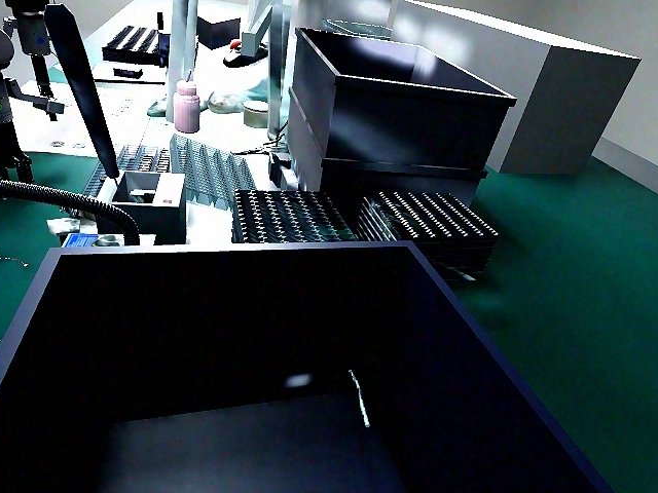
(1) Check: the pink bottle at (187, 97) nearer than 0.5 metres to camera? Write 1 for yes and 0 for no.
Solution: 0
(2) delta depth point (59, 374) vs point (546, 419) in metres?
Solution: about 0.062 metres
(3) Depth reading at point (249, 485) in metres?
Solution: about 0.504 metres
(4) Can you estimate how far point (64, 307) is from the pink bottle at (187, 97) in metres?
Solution: about 1.039 metres
(5) How far from the camera would you say point (122, 136) is in metres?
Solution: about 1.250 metres
(6) What's nearer the camera in this picture, point (64, 307) or point (273, 445)?
Solution: point (64, 307)
